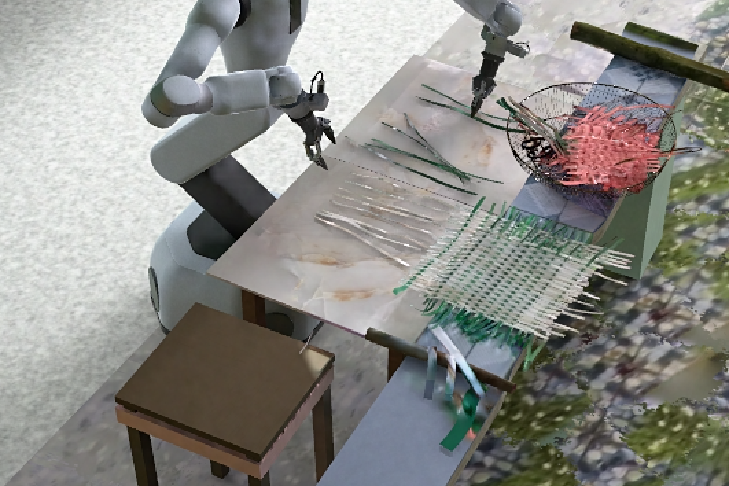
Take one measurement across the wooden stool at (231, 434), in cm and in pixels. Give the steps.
Real size ≈ 54.3 cm
Edge pixels: (126, 427), (333, 441)
Size in the image = √((333 − 126)² + (441 − 427)²) = 207 px
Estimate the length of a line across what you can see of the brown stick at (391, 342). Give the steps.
Real size ≈ 16.1 cm
Edge pixels: (366, 333), (428, 355)
Size in the image = √((428 − 366)² + (355 − 333)²) = 66 px
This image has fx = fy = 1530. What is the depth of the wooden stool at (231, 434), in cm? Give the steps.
Depth = focal length × real size ÷ size in the image = 1530 × 54.3 ÷ 207 = 401.3 cm
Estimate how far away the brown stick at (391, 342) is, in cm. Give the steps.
Depth = focal length × real size ÷ size in the image = 1530 × 16.1 ÷ 66 = 373.2 cm
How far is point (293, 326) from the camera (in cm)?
451.0
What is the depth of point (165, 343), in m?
3.765
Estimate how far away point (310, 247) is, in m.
4.021
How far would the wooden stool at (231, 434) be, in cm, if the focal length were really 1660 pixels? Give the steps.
Depth = focal length × real size ÷ size in the image = 1660 × 54.3 ÷ 207 = 435.4 cm
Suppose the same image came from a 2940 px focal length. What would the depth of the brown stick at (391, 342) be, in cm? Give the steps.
Depth = focal length × real size ÷ size in the image = 2940 × 16.1 ÷ 66 = 717.2 cm
